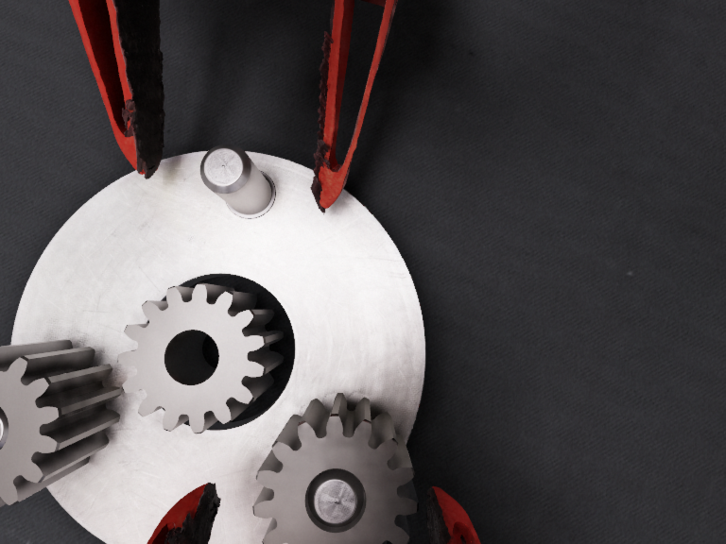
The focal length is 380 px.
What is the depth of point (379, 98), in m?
0.14
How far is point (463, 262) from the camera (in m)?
0.14
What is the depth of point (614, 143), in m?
0.14
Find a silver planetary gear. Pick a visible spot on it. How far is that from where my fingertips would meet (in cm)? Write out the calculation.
Where the fingertips would meet: at (325, 506), depth ≈ 10.1 cm
Silver planetary gear: at (282, 474), depth ≈ 9.8 cm
Ahead = object depth - fingertip depth = 9.8 - 10.1 = -0.3 cm
Right of the fingertips ≈ -1.1 cm
Down from the fingertips ≈ -1.0 cm
Distance = √(ahead² + right² + down²) = √((-0.3)² + (-1.1)² + (-1.0)²) = 1.5 cm
